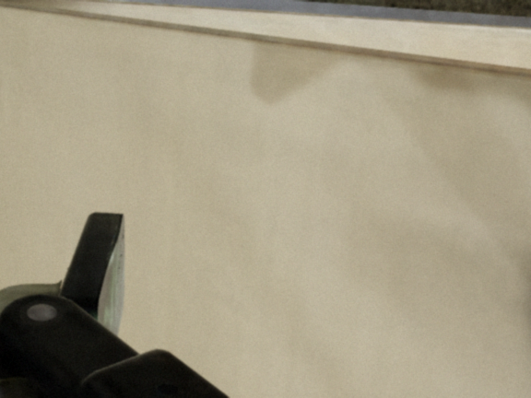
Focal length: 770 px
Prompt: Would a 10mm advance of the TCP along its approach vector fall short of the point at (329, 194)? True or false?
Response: true

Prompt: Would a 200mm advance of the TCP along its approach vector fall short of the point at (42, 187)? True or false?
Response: false

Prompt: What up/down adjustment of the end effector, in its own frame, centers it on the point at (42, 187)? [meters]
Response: 0.024m down

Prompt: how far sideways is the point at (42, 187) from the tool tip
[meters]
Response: 0.084m left

